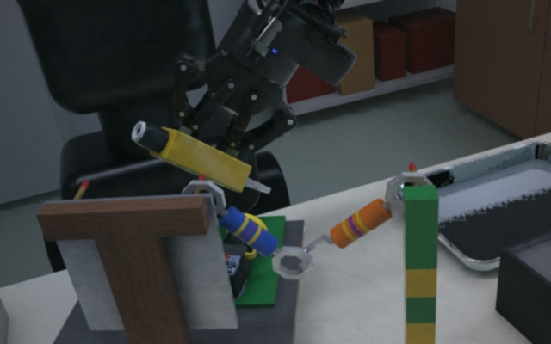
the silver plate @ column 205, row 275 ↔ the blue resistor @ column 246, row 227 distance: 46 mm
distance the surface at column 396, row 288 to the orange resistor @ column 352, row 224: 207 mm
closer to viewer the orange resistor @ column 352, row 224 vs the surface at column 274, row 213: the orange resistor @ column 352, row 224
the surface at column 115, row 110 depth beyond the silver plate @ column 205, row 275: 319 mm
the surface at column 396, row 288 depth: 577 mm
the blue resistor @ column 246, row 227 distance from lens: 413 mm
the surface at column 141, row 157 to the surface at column 277, row 300 straight line: 352 mm
